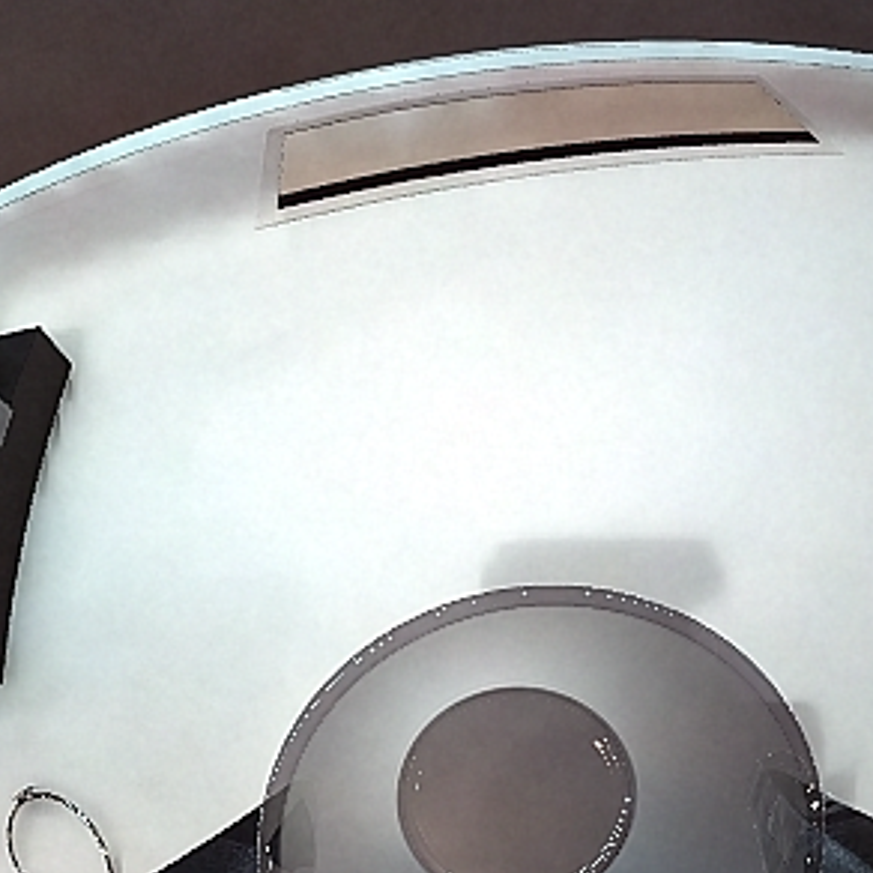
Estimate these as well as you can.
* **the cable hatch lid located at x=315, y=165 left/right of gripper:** Left.
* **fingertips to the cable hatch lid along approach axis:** 27.5 cm.
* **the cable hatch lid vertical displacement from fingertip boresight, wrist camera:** 19.6 cm up.
